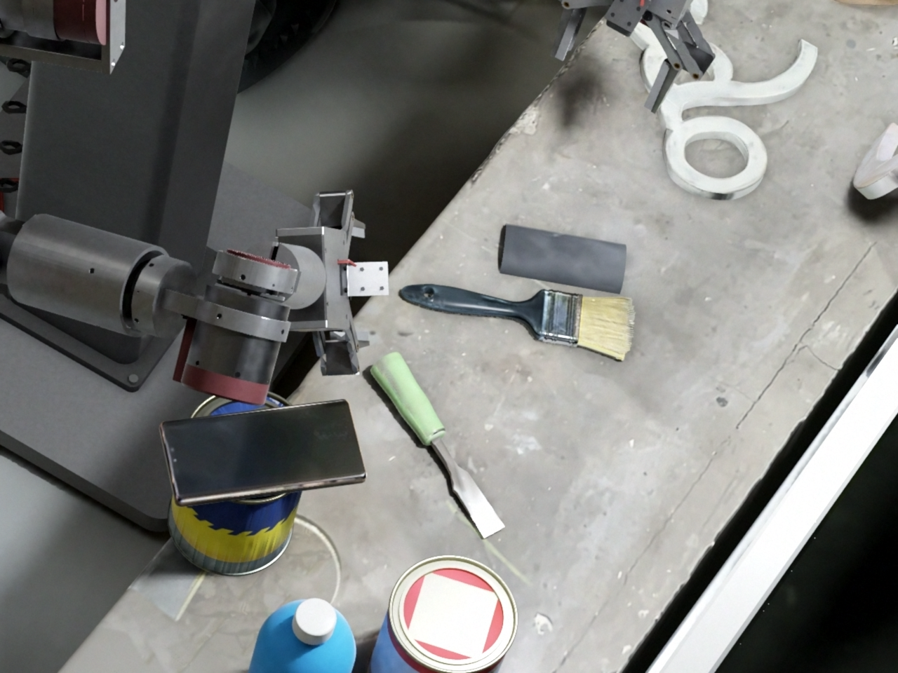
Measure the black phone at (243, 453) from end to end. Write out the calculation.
Physical size ≈ 16.3 cm
Edges: (167, 464), (358, 439)
Size in the image = sqrt((358 - 167)^2 + (464 - 439)^2) = 193 px
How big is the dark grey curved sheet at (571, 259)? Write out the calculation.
Physical size ≈ 11.4 cm
Edges: (503, 248), (625, 269)
Size in the image = sqrt((625 - 503)^2 + (269 - 248)^2) = 124 px
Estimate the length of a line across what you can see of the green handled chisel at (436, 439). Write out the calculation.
Physical size ≈ 18.8 cm
Edges: (381, 357), (497, 530)
Size in the image = sqrt((497 - 381)^2 + (530 - 357)^2) = 208 px
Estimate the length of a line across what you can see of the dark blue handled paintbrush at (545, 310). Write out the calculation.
Physical size ≈ 19.3 cm
Edges: (428, 283), (633, 330)
Size in the image = sqrt((633 - 428)^2 + (330 - 283)^2) = 210 px
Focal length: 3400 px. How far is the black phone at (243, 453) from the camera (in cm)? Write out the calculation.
Depth = focal length * physical size / size in the image = 3400 * 16.3 / 193 = 287.2 cm
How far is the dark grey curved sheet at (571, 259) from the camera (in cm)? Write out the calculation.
Depth = focal length * physical size / size in the image = 3400 * 11.4 / 124 = 312.6 cm
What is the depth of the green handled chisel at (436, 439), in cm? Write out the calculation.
Depth = focal length * physical size / size in the image = 3400 * 18.8 / 208 = 307.3 cm
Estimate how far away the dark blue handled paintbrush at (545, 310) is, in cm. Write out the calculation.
Depth = focal length * physical size / size in the image = 3400 * 19.3 / 210 = 312.5 cm
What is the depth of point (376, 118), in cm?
386.2
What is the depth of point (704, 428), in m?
3.093
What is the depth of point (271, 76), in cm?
386.7
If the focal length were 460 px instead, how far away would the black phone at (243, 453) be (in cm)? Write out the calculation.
Depth = focal length * physical size / size in the image = 460 * 16.3 / 193 = 38.8 cm
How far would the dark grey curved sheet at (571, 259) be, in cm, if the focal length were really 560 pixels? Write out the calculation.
Depth = focal length * physical size / size in the image = 560 * 11.4 / 124 = 51.5 cm
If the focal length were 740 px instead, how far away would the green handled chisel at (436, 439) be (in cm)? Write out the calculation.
Depth = focal length * physical size / size in the image = 740 * 18.8 / 208 = 66.9 cm
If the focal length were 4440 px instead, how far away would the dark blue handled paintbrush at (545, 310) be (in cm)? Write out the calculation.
Depth = focal length * physical size / size in the image = 4440 * 19.3 / 210 = 408.1 cm
